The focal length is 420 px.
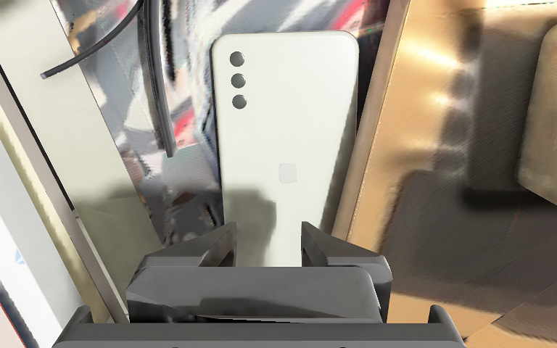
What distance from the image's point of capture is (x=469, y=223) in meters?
0.219

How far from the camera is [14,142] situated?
0.232m

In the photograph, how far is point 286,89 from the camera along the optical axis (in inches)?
8.81

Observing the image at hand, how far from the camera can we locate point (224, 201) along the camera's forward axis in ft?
0.807

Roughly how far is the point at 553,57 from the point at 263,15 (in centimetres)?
13.5

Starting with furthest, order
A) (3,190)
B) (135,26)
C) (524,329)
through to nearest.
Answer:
(524,329) → (135,26) → (3,190)

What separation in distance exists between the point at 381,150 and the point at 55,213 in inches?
7.46

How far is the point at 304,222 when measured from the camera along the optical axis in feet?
0.654

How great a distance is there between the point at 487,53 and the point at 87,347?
19.2cm

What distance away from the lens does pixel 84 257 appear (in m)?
0.265

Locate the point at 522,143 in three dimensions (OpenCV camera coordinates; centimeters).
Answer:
(11.7, -1.4, 20.4)

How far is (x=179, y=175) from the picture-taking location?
0.250 m

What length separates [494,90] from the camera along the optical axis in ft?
0.647

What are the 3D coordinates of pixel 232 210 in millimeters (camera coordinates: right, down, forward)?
(-27, 21, 247)

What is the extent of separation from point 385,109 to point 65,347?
0.513ft

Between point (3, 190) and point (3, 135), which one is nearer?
point (3, 190)

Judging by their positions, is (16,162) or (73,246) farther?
(73,246)
